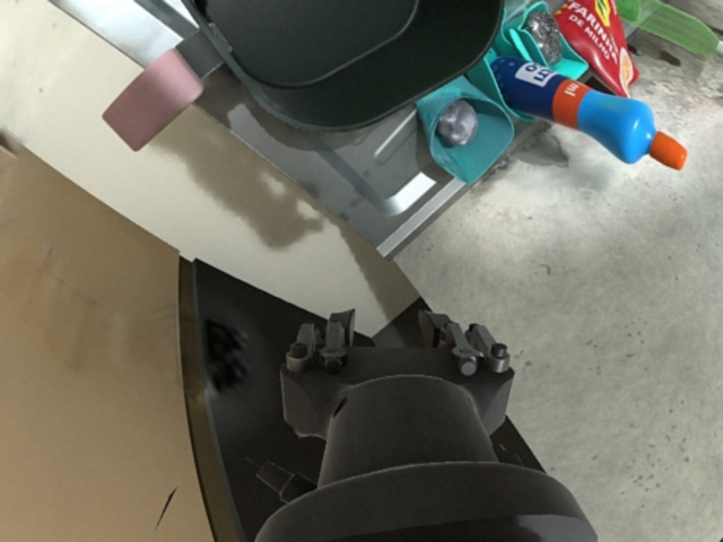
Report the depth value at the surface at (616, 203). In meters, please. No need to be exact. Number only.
0.31
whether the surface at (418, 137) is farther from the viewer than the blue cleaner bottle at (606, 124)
yep
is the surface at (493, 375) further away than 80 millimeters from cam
yep
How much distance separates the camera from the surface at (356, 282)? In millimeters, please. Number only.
1833
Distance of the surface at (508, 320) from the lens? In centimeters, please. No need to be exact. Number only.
35
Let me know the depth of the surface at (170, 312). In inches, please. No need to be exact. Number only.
37
